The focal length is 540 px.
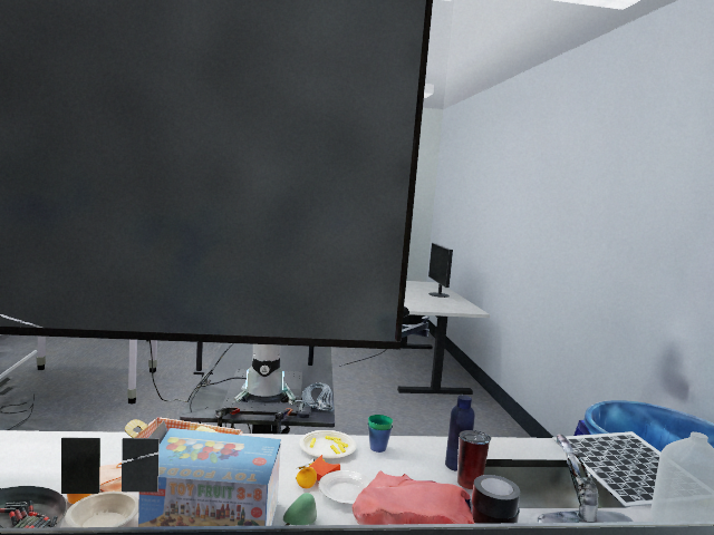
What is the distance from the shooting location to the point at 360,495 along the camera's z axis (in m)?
1.335

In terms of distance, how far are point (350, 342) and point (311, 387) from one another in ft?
4.376

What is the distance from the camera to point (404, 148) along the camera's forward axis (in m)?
1.038

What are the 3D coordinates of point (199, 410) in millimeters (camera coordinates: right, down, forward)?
(-605, 549, 2065)

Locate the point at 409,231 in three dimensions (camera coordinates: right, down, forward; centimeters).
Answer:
(10.4, -7.1, 106.3)

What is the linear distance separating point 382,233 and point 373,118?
0.219 metres

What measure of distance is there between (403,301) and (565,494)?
1129 millimetres

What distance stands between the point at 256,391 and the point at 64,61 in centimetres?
149.2

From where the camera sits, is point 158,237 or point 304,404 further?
point 304,404

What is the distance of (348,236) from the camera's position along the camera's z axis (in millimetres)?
1050

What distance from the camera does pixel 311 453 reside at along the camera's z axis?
162.1cm

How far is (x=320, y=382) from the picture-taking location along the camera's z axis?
245.2cm

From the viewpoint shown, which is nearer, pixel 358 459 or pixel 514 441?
pixel 358 459

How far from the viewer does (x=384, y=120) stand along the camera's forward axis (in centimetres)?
102.5

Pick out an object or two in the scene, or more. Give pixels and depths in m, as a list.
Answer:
- black cylinder (502, 492): 1.390 m
- white plate (336, 483): 1.490 m
- red tumbler (471, 454): 1.501 m
- green toy (301, 515): 1.285 m
- dark grey pan (51, 498): 1.302 m
- orange toy (302, 480): 1.457 m

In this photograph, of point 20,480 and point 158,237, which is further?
point 20,480

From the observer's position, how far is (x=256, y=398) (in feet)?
7.182

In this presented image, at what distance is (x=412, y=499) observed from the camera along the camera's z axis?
1338mm
